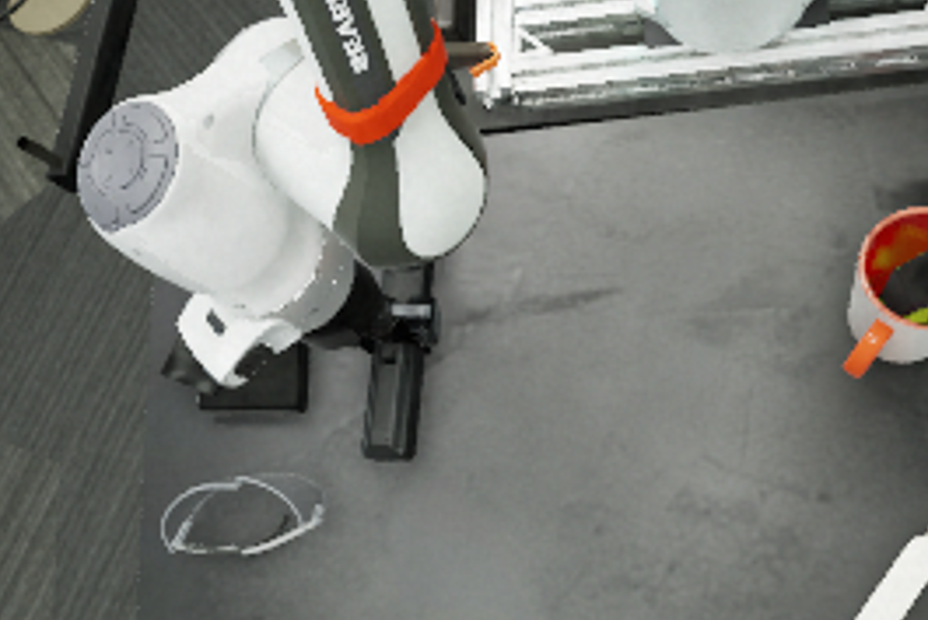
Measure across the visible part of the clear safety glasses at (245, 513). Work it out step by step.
Actual size ≈ 14.8 cm
Endpoints: (165, 513), (325, 513)
Size in the image = 325 - 165 = 160 px
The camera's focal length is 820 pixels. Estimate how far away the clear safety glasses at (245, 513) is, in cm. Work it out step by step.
Depth = focal length × actual size / size in the image = 820 × 14.8 / 160 = 75.8 cm
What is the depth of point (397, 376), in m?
0.72
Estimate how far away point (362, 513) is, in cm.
72.3
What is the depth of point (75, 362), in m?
1.81
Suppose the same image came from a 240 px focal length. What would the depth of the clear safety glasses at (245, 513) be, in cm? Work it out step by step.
Depth = focal length × actual size / size in the image = 240 × 14.8 / 160 = 22.2 cm
